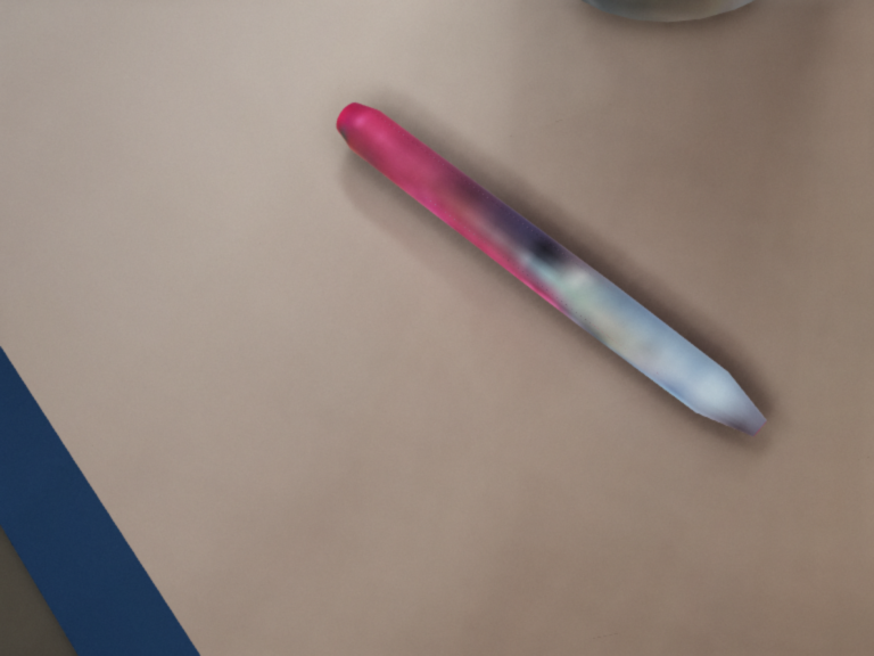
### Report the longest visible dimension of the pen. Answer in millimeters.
~112mm.

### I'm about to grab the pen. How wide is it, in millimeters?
~11mm.

